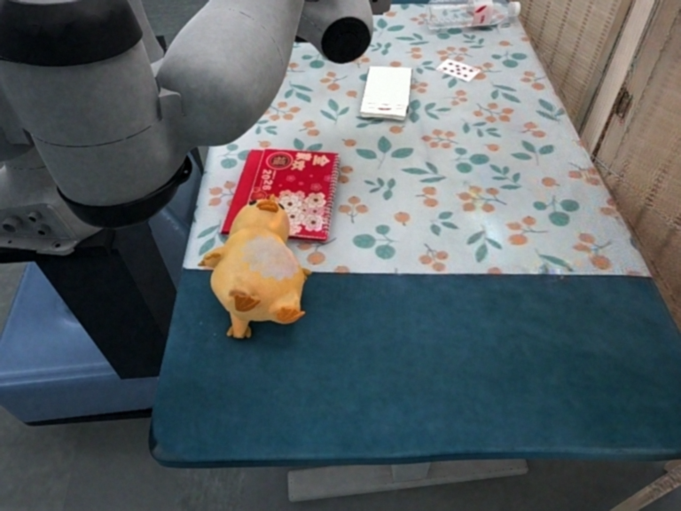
**Question:** The point at (217, 6) — depth? In centimeters, please. Number only.
**Answer:** 50.8

**Question:** What depth would a depth sensor at the camera report for the yellow plush toy near (260, 287)? In centimeters, please. Number only.
**Answer:** 68.0

**Question:** Please tell me the depth of the point at (574, 88) as seen from the camera. In centimeters, please. Number only.
**Answer:** 142.8

